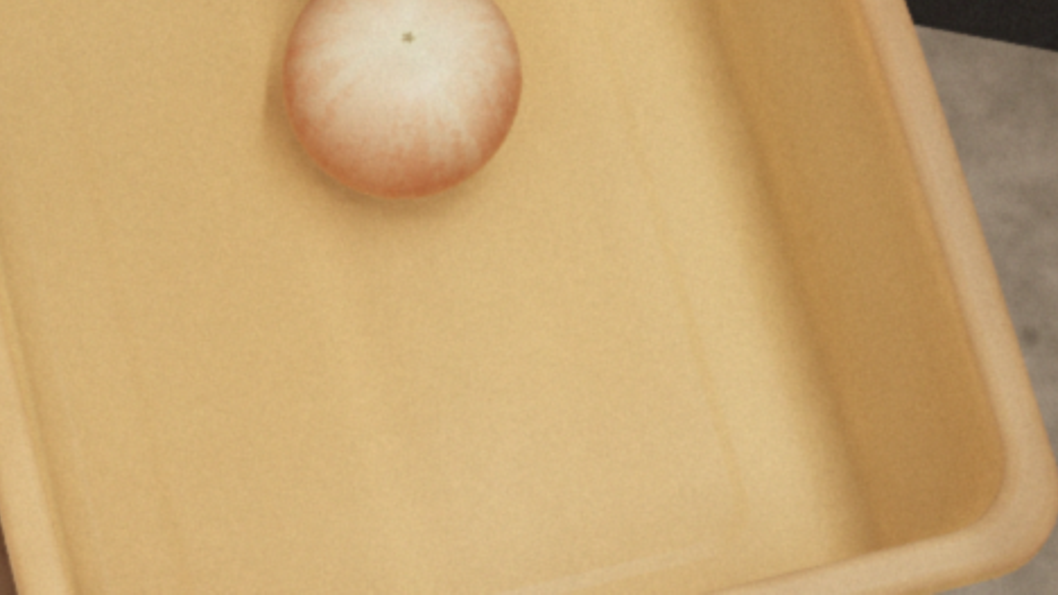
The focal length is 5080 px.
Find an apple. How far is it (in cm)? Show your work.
Position in the image: (414, 64)
Opposite edges: (280, 78), (521, 78)
Size in the image = 521 - 280 = 241 px
Physical size: about 7.2 cm
Depth = focal length * physical size / size in the image = 5080 * 7.2 / 241 = 151.8 cm
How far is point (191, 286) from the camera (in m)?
1.540
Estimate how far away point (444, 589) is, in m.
1.501
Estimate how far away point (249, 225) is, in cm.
155.0
